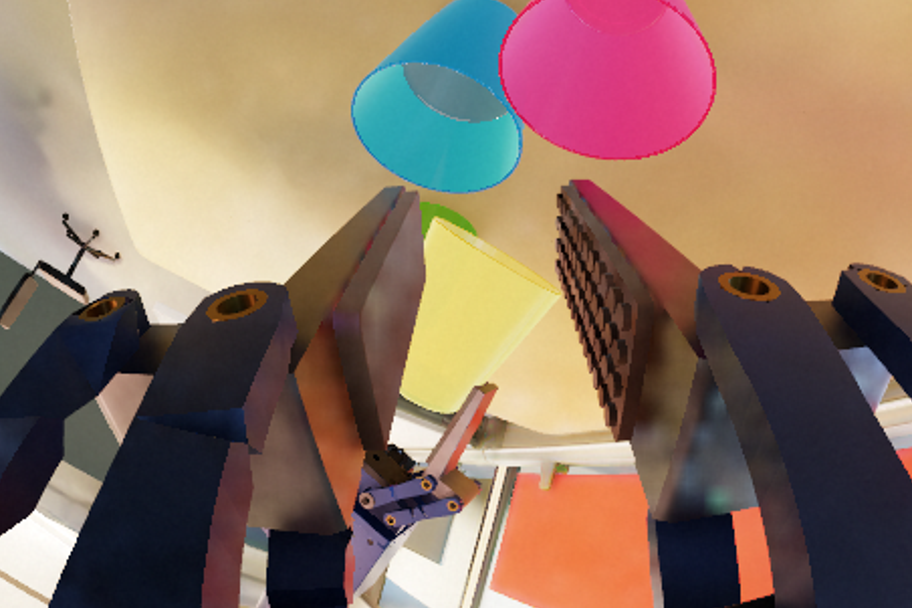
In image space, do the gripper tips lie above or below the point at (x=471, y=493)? above
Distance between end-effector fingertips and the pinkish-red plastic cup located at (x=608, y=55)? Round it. 16 centimetres
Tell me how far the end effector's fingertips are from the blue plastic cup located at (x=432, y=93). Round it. 16 centimetres
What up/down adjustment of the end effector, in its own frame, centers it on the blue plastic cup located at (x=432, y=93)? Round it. up by 2 centimetres
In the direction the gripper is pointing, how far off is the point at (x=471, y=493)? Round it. 8 centimetres
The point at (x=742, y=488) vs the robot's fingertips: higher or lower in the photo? lower
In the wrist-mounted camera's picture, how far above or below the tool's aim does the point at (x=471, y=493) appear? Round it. down by 18 centimetres
